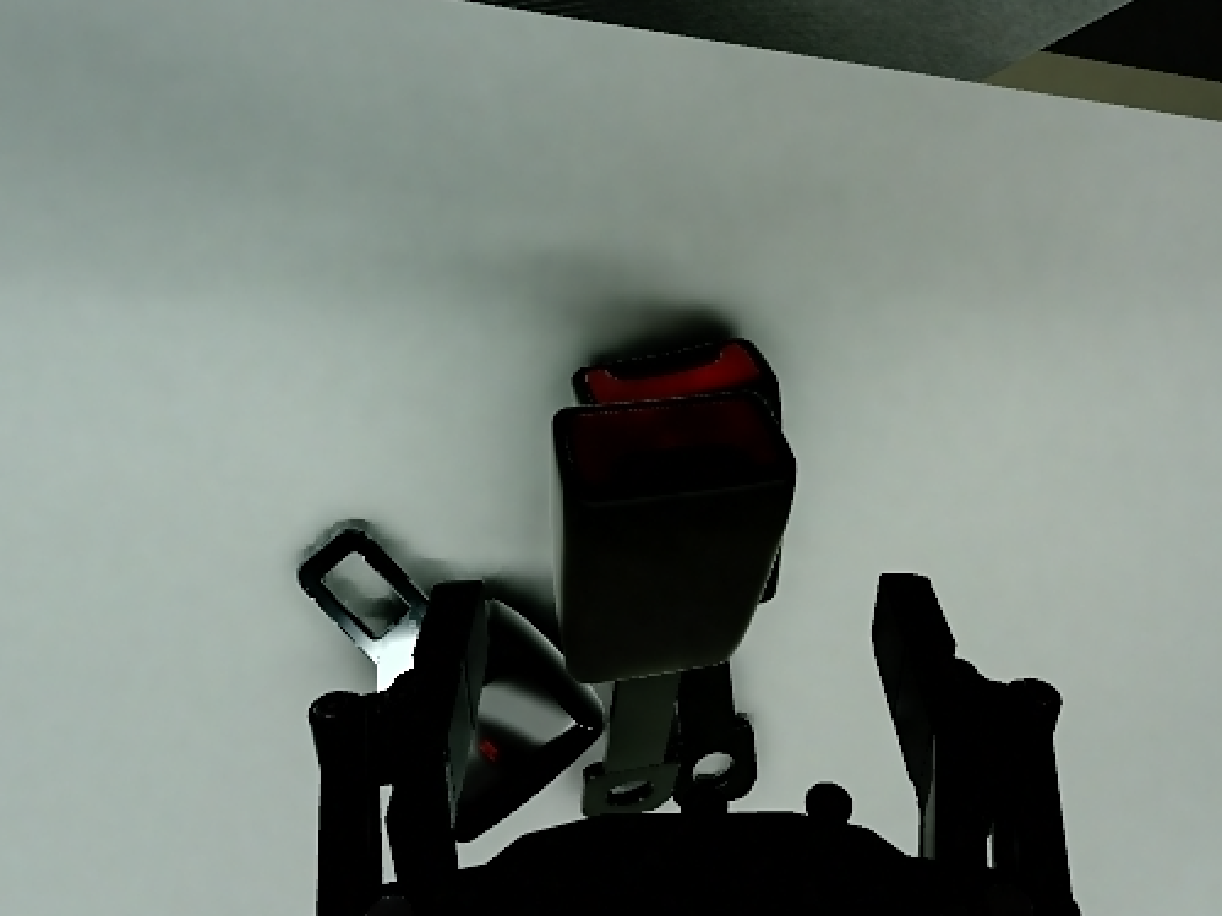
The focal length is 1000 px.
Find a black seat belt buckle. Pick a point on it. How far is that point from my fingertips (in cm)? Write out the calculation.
Where the fingertips would meet: pixel (681, 606), depth ≈ 18.2 cm
Black seat belt buckle: pixel (662, 591), depth ≈ 22.3 cm
Ahead = object depth − fingertip depth = 22.3 − 18.2 = 4.1 cm
Right of the fingertips ≈ -0.4 cm
Down from the fingertips ≈ 0.6 cm
Straight-line distance = √(ahead² + right² + down²) = √(4.1² + (-0.4)² + 0.6²) = 4.2 cm
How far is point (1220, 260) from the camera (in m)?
0.307
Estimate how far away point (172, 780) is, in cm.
27.8
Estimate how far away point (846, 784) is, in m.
0.342
